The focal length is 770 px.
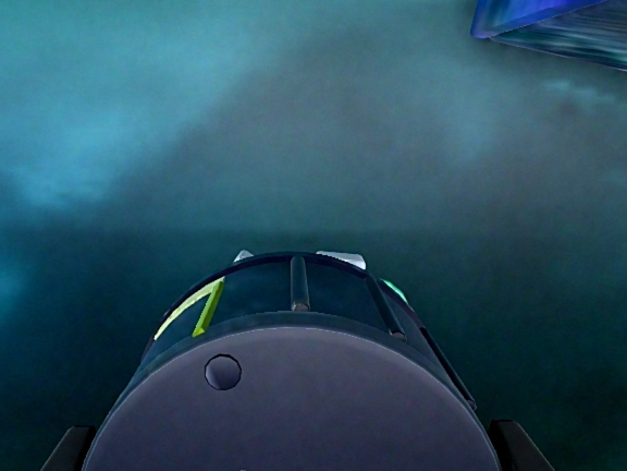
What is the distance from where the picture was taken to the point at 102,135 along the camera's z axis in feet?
0.57

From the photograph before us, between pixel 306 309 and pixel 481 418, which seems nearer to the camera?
pixel 306 309

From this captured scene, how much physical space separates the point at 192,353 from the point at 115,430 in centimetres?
1.4

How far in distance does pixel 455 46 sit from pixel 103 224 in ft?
0.29

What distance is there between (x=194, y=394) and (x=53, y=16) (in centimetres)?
10.9

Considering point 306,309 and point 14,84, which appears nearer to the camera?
point 306,309

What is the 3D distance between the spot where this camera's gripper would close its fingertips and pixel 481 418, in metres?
0.09

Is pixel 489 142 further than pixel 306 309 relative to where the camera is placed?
Yes

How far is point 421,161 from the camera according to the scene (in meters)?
0.18

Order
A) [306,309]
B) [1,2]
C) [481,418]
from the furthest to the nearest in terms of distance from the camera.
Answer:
[481,418]
[1,2]
[306,309]

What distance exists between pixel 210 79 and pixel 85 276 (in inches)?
2.14

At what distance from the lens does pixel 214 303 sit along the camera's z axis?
11.1 cm

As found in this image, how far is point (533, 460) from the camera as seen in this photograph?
0.10 m

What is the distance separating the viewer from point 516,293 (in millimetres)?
182

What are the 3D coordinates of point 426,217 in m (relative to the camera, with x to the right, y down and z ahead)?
(0.026, -0.004, 0.178)

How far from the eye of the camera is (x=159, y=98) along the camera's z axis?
0.17 metres

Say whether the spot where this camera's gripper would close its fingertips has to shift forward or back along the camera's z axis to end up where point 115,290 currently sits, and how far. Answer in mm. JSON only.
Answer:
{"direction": "forward", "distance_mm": 68}

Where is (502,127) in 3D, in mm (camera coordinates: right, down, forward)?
(42, -24, 175)

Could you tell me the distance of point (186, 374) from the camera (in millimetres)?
93

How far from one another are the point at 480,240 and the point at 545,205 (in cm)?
1.7

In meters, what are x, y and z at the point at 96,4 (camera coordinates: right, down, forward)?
(-0.048, -0.051, 0.167)

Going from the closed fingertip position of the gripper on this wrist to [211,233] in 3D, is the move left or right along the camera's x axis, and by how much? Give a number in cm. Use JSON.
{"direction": "left", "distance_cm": 2.0}

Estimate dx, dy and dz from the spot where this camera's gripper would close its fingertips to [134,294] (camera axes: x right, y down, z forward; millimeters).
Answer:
(-39, -16, 68)

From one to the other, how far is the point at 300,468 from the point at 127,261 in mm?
96

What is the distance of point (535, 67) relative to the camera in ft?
0.57

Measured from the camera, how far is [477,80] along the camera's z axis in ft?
0.57

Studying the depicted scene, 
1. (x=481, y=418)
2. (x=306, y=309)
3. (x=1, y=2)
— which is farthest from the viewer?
(x=481, y=418)
